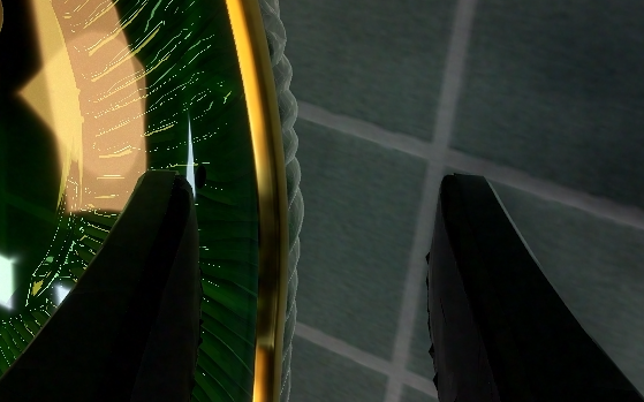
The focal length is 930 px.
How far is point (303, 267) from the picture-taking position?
159mm

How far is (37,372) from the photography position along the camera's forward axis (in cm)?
8.5

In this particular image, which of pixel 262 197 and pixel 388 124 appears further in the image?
pixel 388 124

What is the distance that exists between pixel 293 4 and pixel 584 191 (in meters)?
0.05

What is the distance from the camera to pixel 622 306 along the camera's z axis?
0.428 feet

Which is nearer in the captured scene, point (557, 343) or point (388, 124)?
point (557, 343)

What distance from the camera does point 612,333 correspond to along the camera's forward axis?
0.434 feet

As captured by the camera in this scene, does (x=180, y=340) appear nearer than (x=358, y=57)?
Yes

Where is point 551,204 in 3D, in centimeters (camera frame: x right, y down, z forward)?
(3.2, 0.0, 13.2)

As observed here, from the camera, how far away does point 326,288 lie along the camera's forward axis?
6.21 inches

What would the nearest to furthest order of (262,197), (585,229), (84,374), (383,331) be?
(84,374)
(262,197)
(585,229)
(383,331)

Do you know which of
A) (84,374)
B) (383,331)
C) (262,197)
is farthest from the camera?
(383,331)

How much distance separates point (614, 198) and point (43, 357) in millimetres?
78

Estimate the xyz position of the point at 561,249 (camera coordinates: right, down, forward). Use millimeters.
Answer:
(34, 7, 133)

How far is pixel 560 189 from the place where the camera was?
5.13 inches

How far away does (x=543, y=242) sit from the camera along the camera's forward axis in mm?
134

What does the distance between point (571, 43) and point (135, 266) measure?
0.212 ft

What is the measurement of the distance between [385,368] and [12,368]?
0.08 meters

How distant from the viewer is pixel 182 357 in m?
0.11

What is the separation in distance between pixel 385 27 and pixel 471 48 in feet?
0.05

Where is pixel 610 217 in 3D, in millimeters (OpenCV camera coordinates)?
(39, 2, 128)

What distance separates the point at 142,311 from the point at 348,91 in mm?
63

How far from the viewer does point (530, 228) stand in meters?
0.13
